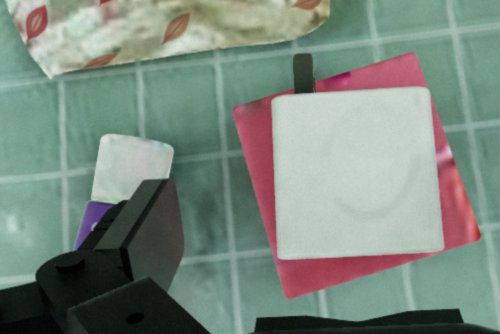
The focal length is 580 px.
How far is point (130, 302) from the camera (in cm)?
8.4
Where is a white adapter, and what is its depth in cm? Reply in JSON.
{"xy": [328, 164], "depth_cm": 17.7}
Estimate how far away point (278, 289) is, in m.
0.27
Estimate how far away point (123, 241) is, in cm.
11.4
